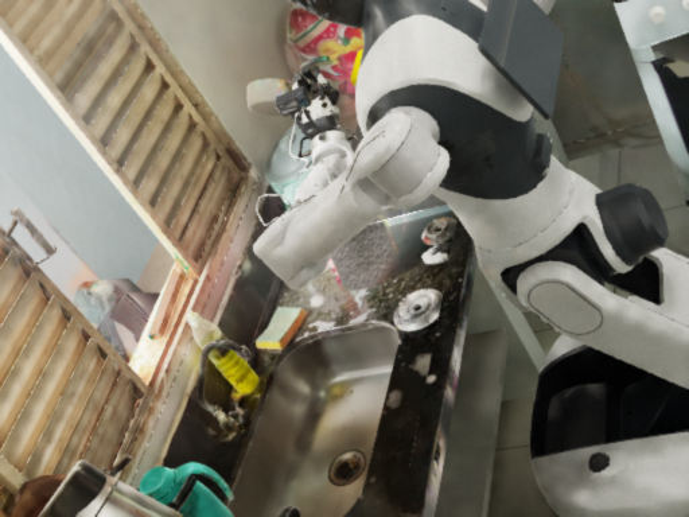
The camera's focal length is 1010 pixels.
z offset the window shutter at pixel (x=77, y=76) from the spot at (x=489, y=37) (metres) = 0.4
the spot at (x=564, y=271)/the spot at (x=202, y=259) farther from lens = spot at (x=202, y=259)
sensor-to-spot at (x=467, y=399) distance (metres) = 2.5
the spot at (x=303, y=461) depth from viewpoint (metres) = 2.1
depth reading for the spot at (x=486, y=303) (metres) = 2.6
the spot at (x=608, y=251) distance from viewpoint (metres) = 1.8
